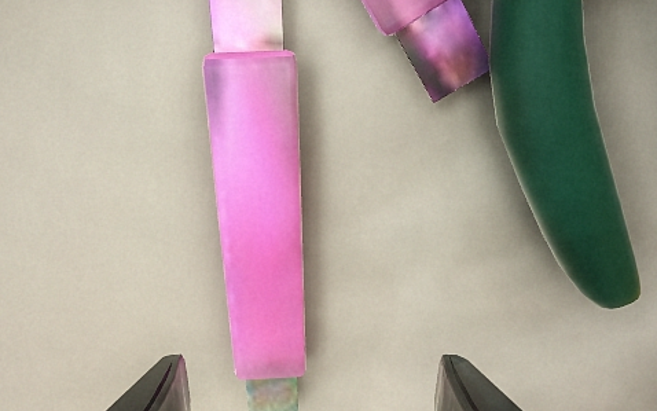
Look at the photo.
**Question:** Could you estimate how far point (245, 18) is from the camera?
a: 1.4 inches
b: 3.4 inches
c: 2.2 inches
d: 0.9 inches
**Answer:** b

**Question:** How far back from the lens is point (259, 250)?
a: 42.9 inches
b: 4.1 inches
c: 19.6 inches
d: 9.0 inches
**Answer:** b

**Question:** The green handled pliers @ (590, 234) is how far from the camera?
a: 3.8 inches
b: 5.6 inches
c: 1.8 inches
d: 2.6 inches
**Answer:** a

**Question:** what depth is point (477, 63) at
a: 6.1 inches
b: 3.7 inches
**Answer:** b

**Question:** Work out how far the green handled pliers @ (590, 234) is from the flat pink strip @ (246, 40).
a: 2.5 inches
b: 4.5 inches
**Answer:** a

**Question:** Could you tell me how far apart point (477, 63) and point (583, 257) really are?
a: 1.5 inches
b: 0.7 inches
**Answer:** a

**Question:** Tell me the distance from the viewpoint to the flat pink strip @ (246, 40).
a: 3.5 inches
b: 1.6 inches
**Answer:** a

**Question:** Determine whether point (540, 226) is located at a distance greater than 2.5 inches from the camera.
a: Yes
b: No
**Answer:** a

